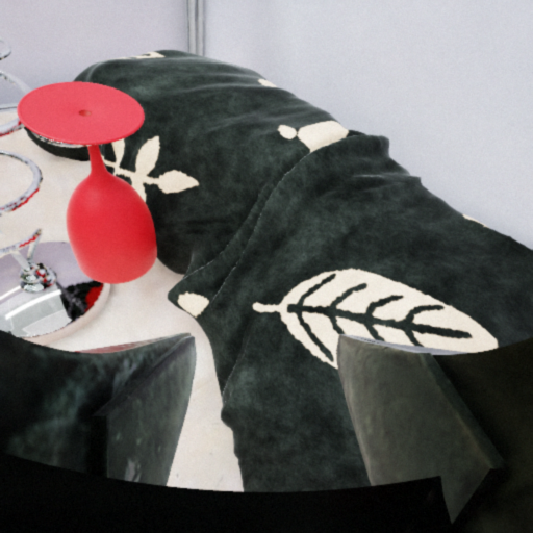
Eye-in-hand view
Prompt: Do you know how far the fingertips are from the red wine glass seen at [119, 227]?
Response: 8.5 inches

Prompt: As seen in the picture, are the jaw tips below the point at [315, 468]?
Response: no

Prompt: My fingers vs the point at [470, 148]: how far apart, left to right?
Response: 9.1 inches right

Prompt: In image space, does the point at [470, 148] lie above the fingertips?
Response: yes

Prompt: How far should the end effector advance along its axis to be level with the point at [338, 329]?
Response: 3.8 inches

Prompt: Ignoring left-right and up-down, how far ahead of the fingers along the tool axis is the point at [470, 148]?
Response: 11.2 inches

